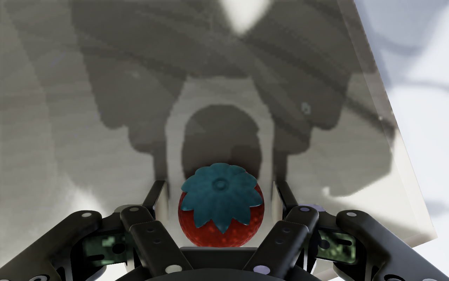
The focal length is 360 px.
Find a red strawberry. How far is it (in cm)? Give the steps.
Location: (212, 194)
Edge pixels: (178, 205), (264, 205)
Size in pixels = 264 - 178 = 86 px
Real size ~ 4.2 cm
Distance = focal length * real size / size in pixels = 360 * 4.2 / 86 = 17.6 cm
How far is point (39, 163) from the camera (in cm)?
20.2
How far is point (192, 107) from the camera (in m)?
0.194
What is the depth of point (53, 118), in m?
0.196
